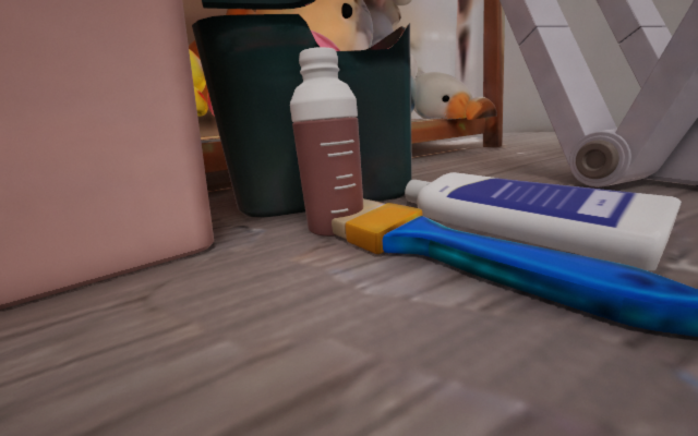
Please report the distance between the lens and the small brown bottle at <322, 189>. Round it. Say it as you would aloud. sixteen centimetres
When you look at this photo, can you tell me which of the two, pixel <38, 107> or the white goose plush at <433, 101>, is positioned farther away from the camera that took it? the white goose plush at <433, 101>
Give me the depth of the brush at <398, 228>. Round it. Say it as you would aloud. fifteen centimetres
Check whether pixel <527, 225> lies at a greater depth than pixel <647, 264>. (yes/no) yes
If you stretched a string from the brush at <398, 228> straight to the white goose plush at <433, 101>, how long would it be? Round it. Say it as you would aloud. thirty-eight centimetres
